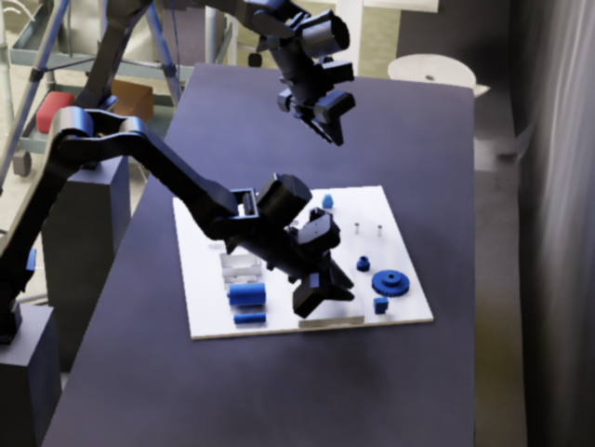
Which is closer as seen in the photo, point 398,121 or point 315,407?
point 315,407

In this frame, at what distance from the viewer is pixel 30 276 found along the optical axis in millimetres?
1749

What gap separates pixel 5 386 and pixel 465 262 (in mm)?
782

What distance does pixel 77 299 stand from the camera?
2.350m

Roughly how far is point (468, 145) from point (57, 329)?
89.7cm

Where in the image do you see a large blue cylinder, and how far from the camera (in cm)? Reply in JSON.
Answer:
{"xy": [252, 296], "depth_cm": 188.1}

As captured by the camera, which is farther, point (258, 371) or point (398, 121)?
point (398, 121)

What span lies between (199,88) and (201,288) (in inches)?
26.87

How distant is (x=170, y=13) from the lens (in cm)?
328.6

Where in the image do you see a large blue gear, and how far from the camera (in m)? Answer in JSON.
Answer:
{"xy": [389, 282], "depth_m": 1.931}

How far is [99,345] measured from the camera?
181.8 centimetres

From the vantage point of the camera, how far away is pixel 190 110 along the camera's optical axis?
241.4 centimetres

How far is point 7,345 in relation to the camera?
5.947 feet

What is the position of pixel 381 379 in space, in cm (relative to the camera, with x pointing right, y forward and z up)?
(12.5, 177.9, -23.2)

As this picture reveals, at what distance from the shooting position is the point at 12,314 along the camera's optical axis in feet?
5.896

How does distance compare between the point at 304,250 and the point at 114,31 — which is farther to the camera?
the point at 114,31

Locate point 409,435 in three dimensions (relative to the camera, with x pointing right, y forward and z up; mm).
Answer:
(158, 1686, -299)

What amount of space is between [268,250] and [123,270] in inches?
12.25

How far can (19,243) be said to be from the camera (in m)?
1.728
